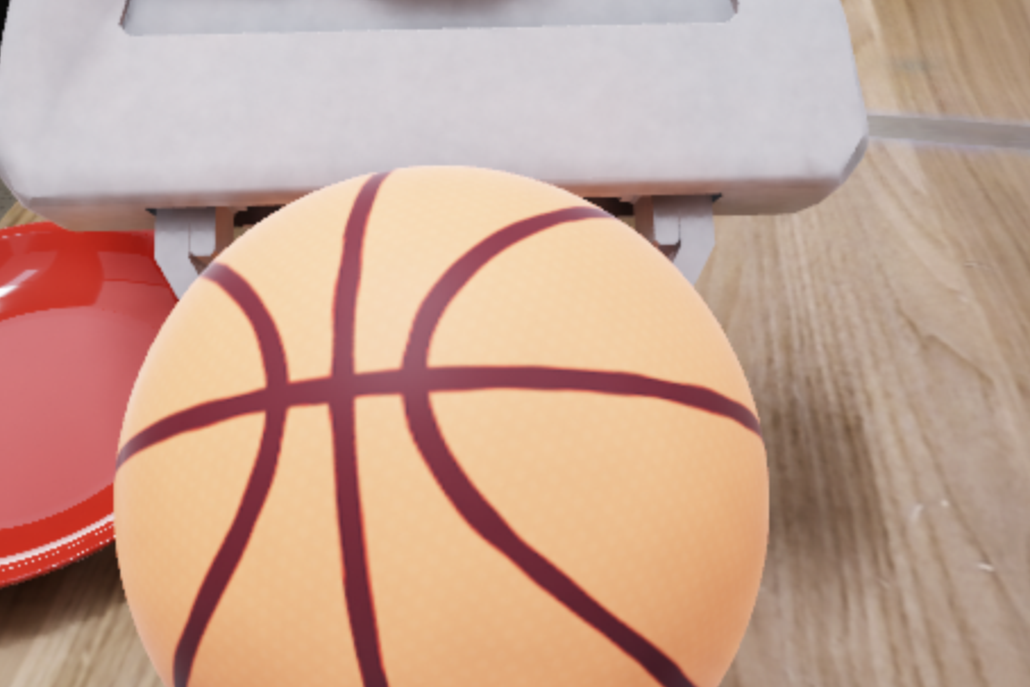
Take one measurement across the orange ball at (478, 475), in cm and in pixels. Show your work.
True span ≈ 10.0 cm
Edge pixels: (116, 475), (766, 475)
Span in the image = 766 - 116 = 650 px
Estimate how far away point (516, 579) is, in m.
0.130
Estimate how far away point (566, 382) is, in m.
0.138
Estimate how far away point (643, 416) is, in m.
0.141
